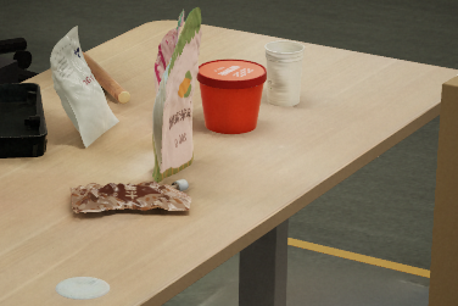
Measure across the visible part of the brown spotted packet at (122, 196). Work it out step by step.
Real span ≈ 18.4 cm
Opposite edges: (70, 197), (188, 195)
Span in the image = sqrt((188 - 70)^2 + (197 - 195)^2) = 118 px
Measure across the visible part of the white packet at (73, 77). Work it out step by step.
Real span ≈ 17.3 cm
Opposite edges: (58, 41), (99, 135)
Span in the image = sqrt((99 - 58)^2 + (135 - 41)^2) = 103 px
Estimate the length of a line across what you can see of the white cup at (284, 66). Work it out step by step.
Real span ≈ 11.9 cm
Opposite edges: (284, 40), (284, 106)
Span in the image = 106 - 40 = 66 px
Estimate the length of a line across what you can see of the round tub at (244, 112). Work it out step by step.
Real span ≈ 9.7 cm
Opposite edges: (202, 107), (259, 108)
Span in the image = sqrt((259 - 202)^2 + (108 - 107)^2) = 57 px
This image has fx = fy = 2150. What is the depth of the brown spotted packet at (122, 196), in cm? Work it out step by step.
Distance = focal length * real span / span in the image = 2150 * 18.4 / 118 = 335.3 cm
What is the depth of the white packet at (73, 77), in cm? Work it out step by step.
Distance = focal length * real span / span in the image = 2150 * 17.3 / 103 = 361.1 cm
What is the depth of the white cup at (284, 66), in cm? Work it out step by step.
Distance = focal length * real span / span in the image = 2150 * 11.9 / 66 = 387.7 cm
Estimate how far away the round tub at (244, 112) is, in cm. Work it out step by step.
Distance = focal length * real span / span in the image = 2150 * 9.7 / 57 = 365.9 cm
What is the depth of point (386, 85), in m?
3.89
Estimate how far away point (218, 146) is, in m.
3.59
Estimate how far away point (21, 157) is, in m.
3.54
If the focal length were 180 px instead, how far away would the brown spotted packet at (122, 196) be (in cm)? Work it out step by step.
Distance = focal length * real span / span in the image = 180 * 18.4 / 118 = 28.1 cm
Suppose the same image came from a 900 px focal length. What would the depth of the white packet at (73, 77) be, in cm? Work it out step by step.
Distance = focal length * real span / span in the image = 900 * 17.3 / 103 = 151.2 cm
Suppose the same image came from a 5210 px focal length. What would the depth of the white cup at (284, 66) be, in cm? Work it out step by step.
Distance = focal length * real span / span in the image = 5210 * 11.9 / 66 = 939.4 cm
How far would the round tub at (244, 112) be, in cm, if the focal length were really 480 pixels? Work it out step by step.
Distance = focal length * real span / span in the image = 480 * 9.7 / 57 = 81.7 cm
